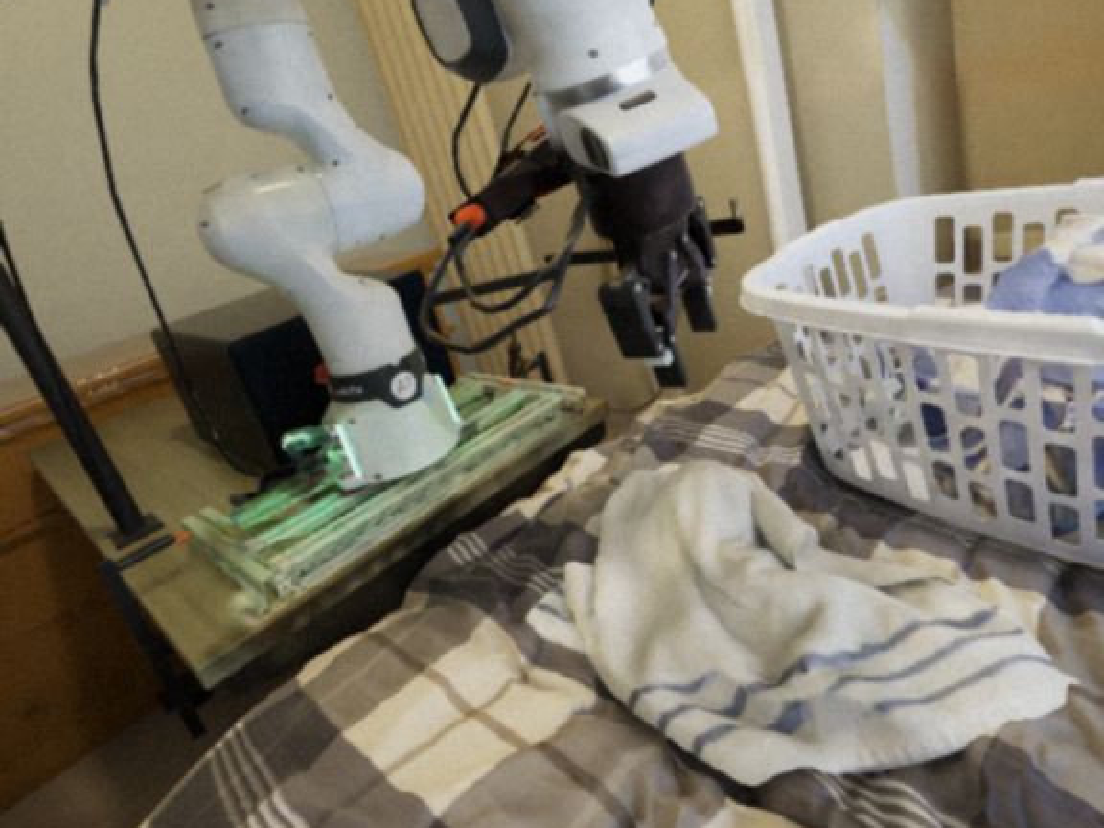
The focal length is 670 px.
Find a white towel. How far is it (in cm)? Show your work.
Position in the image: (717, 608)
Opposite edges: (600, 539), (963, 747)
Apparent size = √((963 - 600)² + (747 - 539)²) = 418 px
True size ≈ 35.1 cm
Depth = focal length · true size / apparent size = 670 · 35.1 / 418 = 56.3 cm
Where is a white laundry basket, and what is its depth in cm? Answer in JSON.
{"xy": [909, 472], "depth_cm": 75.7}
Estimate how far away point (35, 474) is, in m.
1.54
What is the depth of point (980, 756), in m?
0.42
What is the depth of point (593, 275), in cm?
241.4
